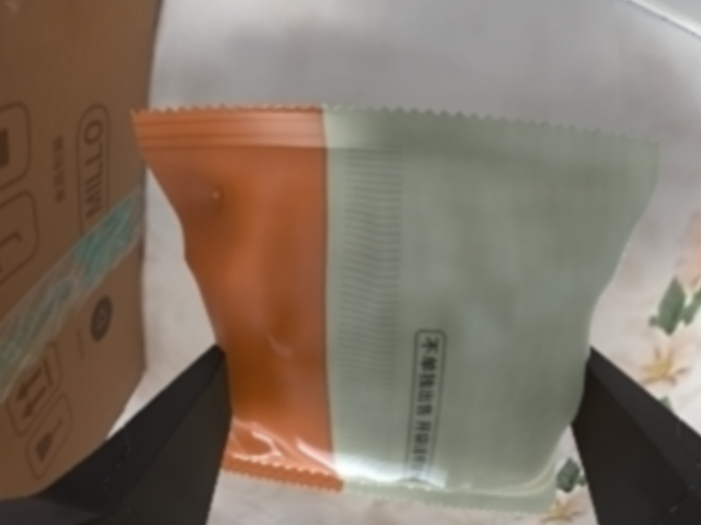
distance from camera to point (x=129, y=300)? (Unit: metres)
0.170 metres.

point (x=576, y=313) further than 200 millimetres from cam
Nope.

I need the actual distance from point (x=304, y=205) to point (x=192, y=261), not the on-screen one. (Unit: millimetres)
27 millimetres.

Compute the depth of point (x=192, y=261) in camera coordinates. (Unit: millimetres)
100 millimetres.

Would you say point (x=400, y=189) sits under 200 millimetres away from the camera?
Yep.

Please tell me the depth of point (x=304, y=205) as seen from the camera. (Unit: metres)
0.097 metres.

